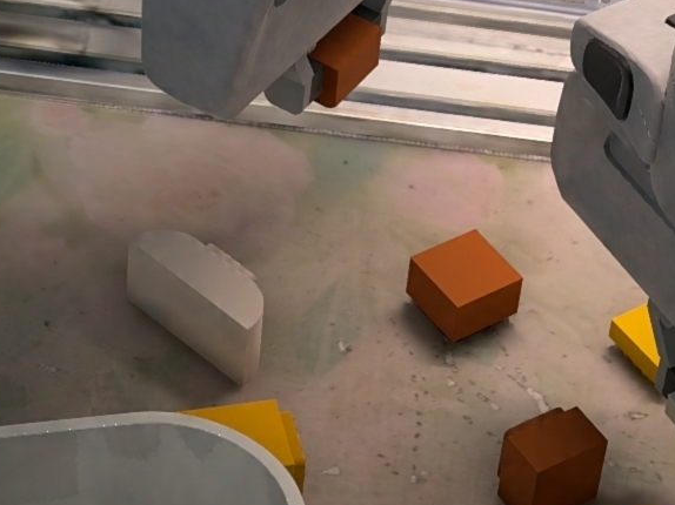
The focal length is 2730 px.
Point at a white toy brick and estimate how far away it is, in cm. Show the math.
Position in the image: (218, 298)
Edges: (129, 238), (260, 341)
Apparent size = sqrt((260 - 129)^2 + (341 - 238)^2) = 167 px
Physical size: about 6.5 cm
Distance = focal length * physical size / apparent size = 2730 * 6.5 / 167 = 106.3 cm
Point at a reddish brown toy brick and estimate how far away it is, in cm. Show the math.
Position in the image: (563, 468)
Edges: (497, 489), (606, 438)
Apparent size = sqrt((606 - 497)^2 + (489 - 438)^2) = 120 px
Physical size: about 4.6 cm
Distance = focal length * physical size / apparent size = 2730 * 4.6 / 120 = 104.6 cm
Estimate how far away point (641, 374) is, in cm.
105.4
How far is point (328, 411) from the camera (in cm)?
102.0
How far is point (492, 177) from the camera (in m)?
1.129
